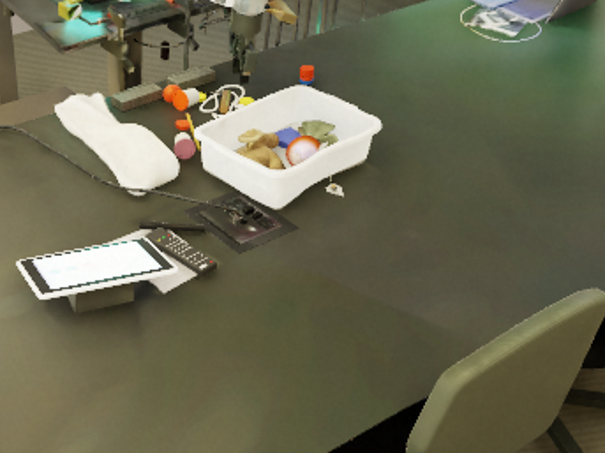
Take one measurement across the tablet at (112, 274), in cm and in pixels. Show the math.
Real size ≈ 26.3 cm
Edges: (33, 289), (172, 263)
Apparent size = √((172 - 33)² + (289 - 263)²) = 141 px
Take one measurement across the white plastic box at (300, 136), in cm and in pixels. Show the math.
Real size ≈ 36.6 cm
Edges: (219, 177), (357, 108)
Apparent size = √((357 - 219)² + (177 - 108)²) = 154 px
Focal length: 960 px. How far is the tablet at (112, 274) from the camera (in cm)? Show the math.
Depth = focal length · real size / apparent size = 960 · 26.3 / 141 = 179.1 cm
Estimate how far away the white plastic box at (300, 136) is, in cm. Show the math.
Depth = focal length · real size / apparent size = 960 · 36.6 / 154 = 228.2 cm
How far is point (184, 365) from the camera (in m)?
1.68
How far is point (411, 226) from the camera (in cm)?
202.0
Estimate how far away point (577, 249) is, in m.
1.97
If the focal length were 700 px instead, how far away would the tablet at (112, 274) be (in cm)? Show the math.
Depth = focal length · real size / apparent size = 700 · 26.3 / 141 = 130.6 cm
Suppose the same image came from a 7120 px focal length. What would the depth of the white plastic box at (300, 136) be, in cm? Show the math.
Depth = focal length · real size / apparent size = 7120 · 36.6 / 154 = 1692.2 cm
